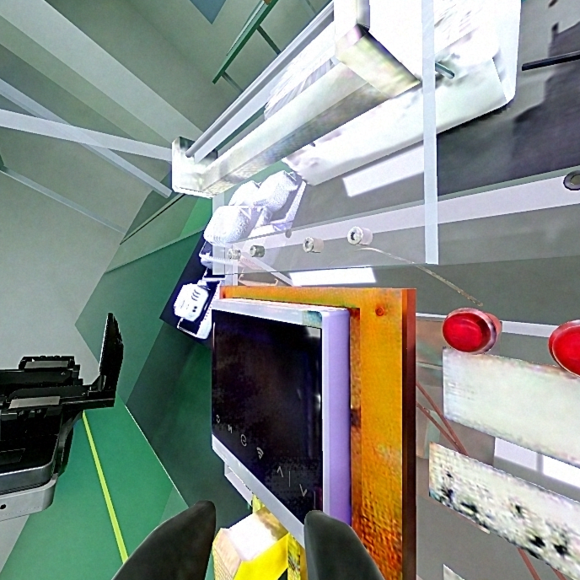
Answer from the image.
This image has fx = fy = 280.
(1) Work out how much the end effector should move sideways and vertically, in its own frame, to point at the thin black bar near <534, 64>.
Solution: You'd move 13.8 cm right and 17.4 cm up.
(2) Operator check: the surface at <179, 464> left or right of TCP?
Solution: Hmm, left.
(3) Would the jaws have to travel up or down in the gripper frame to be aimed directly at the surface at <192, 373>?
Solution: It's down.
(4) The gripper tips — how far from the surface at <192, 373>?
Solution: The surface at <192, 373> is 39.9 cm away.
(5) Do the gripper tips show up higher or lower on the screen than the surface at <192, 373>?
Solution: In the picture, the gripper tips appear lower than the surface at <192, 373>.
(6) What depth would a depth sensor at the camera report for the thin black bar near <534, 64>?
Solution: Somewhere near 14.5 cm.
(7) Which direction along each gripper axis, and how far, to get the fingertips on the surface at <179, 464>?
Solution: You'd move 12.5 cm left, 17.5 cm down and 28.4 cm forward.
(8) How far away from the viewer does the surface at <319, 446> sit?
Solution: That's 9.5 cm.
